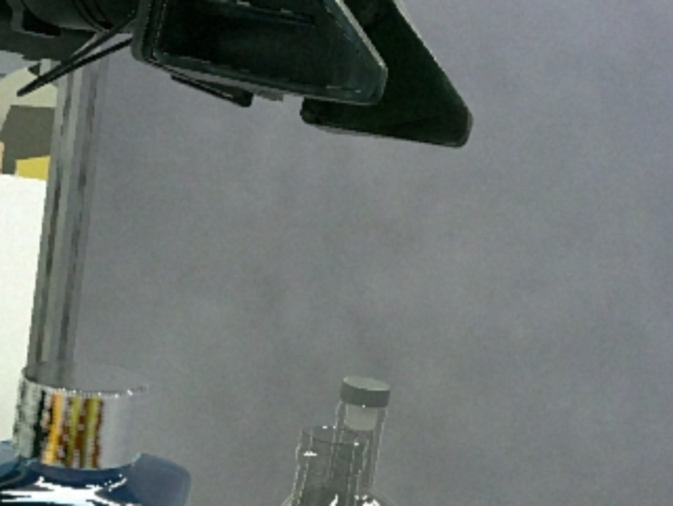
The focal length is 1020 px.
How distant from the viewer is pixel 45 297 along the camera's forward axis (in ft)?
3.013

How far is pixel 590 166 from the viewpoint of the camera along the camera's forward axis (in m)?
0.668

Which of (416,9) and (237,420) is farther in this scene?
(237,420)

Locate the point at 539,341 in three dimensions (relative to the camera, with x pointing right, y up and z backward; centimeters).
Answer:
(13.8, -6.0, -68.9)

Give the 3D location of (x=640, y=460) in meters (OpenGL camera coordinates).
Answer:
(0.195, -0.133, -0.650)

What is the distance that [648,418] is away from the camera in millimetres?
647

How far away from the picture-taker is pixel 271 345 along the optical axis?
82.7cm

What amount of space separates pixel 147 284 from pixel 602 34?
0.454 meters

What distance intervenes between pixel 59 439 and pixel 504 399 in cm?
49.8

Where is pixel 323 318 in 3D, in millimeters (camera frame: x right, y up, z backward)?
(-10, -51, -794)

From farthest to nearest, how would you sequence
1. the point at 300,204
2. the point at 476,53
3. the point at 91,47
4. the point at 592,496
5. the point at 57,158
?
1. the point at 57,158
2. the point at 300,204
3. the point at 476,53
4. the point at 592,496
5. the point at 91,47

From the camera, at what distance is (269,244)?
2.713 feet

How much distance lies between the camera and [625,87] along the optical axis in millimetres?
655

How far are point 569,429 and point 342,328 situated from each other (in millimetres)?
194

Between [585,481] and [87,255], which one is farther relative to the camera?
[87,255]

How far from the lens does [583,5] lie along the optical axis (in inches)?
26.39

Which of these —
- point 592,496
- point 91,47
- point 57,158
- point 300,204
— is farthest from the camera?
point 57,158

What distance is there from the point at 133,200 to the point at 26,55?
37.7 cm

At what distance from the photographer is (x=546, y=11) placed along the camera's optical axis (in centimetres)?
68.5

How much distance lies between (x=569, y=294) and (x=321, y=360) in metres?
0.212

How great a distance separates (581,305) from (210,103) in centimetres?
36.5

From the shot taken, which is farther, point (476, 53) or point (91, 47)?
point (476, 53)

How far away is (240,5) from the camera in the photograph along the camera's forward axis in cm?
34.2
